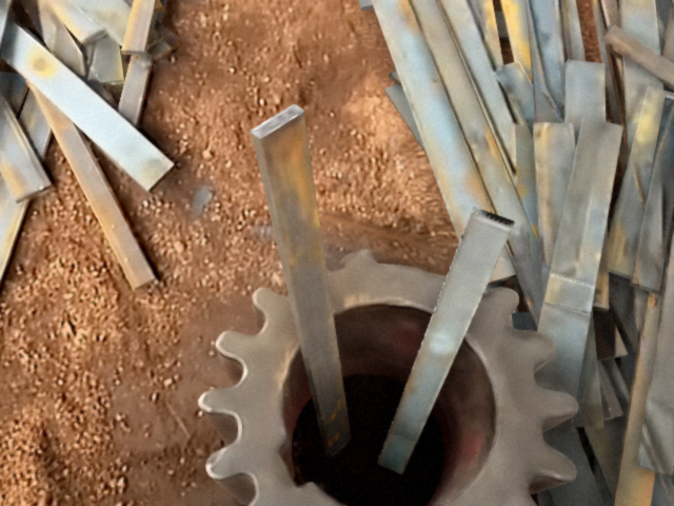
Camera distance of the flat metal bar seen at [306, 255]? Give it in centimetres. around 28.7 centimetres
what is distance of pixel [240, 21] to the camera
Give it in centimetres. around 62.8 centimetres
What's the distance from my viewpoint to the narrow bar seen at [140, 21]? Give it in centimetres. around 56.9 centimetres
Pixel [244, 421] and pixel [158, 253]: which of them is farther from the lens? pixel [158, 253]
